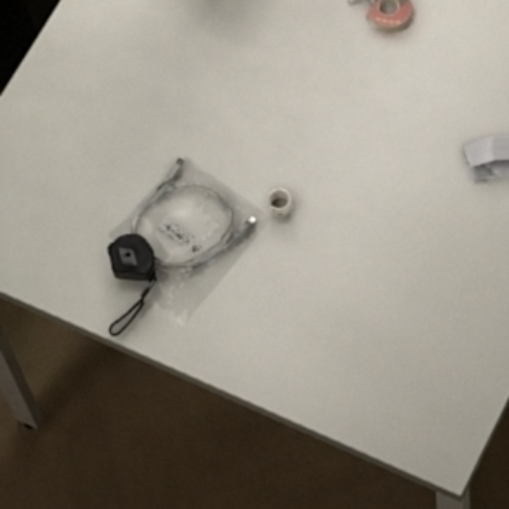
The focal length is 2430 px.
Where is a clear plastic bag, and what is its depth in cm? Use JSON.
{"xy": [218, 224], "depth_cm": 312.0}
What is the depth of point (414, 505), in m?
3.711
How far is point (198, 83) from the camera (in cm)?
323.4
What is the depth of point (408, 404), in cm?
302.3
